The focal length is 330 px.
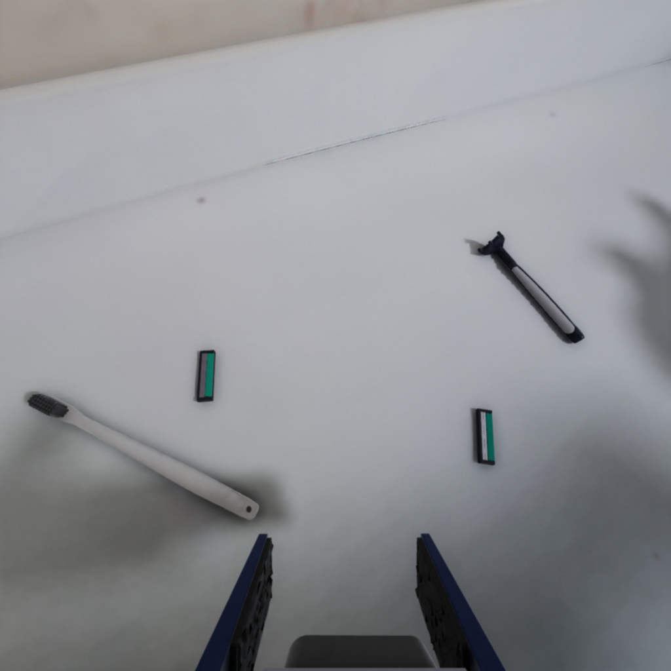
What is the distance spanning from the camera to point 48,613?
18.2cm

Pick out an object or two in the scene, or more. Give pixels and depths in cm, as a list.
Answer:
- razor handle (558, 315): 27.3 cm
- green cartridge (484, 448): 23.0 cm

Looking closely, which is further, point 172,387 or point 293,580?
point 172,387

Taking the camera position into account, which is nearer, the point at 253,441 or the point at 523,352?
the point at 253,441

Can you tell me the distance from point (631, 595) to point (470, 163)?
15.09 inches

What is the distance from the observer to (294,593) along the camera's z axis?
0.634 ft

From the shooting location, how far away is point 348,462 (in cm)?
22.4

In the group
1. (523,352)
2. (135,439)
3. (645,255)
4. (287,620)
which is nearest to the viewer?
(287,620)

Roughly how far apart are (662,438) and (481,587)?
181mm

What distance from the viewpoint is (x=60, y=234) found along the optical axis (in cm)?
28.3

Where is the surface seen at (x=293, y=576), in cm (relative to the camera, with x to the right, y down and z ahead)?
(-2.5, 14.5, 19.6)

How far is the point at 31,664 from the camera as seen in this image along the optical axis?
17.3 cm

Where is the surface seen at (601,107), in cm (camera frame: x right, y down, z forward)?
(33.7, -28.9, 41.5)

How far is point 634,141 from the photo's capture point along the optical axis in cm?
39.1

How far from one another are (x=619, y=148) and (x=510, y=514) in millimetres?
436

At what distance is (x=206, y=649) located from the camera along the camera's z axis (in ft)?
0.294

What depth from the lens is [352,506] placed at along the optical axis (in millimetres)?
214

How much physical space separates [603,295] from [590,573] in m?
0.222
